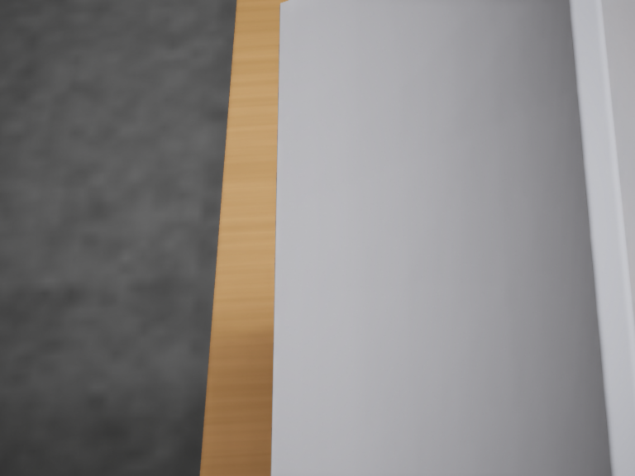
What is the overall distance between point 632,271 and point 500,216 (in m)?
0.144

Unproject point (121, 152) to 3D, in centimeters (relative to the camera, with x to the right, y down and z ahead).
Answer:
(-15.4, -6.7, 186.2)

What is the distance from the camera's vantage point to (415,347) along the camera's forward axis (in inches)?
22.92

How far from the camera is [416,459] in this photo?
561 millimetres

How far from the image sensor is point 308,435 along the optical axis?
0.581 metres

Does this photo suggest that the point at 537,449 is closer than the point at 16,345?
Yes

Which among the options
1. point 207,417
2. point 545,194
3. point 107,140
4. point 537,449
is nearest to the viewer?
point 537,449

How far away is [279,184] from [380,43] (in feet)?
0.166

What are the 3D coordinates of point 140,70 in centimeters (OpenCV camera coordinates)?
(-14.3, -13.5, 191.6)

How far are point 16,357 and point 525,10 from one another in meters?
1.154

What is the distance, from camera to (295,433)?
58.3 cm

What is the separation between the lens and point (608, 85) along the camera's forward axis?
47.8 cm

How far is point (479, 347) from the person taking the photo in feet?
1.881

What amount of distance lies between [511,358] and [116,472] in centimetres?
112.6

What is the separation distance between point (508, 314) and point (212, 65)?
134.9 centimetres

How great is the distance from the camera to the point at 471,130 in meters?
0.618

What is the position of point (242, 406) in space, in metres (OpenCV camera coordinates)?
(-0.025, 0.055, 0.778)

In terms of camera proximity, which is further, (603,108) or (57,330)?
(57,330)

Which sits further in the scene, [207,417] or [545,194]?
[207,417]

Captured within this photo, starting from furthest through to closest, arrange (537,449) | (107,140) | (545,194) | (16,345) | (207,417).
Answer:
(107,140) → (16,345) → (207,417) → (545,194) → (537,449)

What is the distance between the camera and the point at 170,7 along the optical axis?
1958 mm

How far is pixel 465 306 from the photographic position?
1.913 ft

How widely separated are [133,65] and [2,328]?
27.3 centimetres
